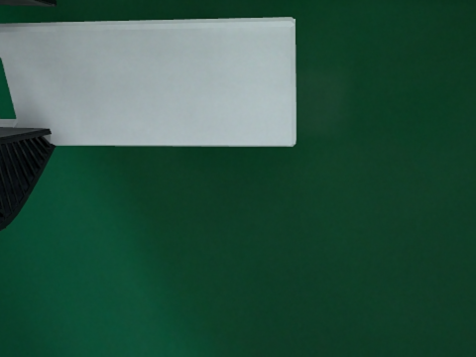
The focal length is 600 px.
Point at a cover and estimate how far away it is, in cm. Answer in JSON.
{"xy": [152, 94], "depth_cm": 17.5}
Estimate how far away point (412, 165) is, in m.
0.23
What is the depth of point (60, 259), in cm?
28.0
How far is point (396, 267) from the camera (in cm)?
23.9
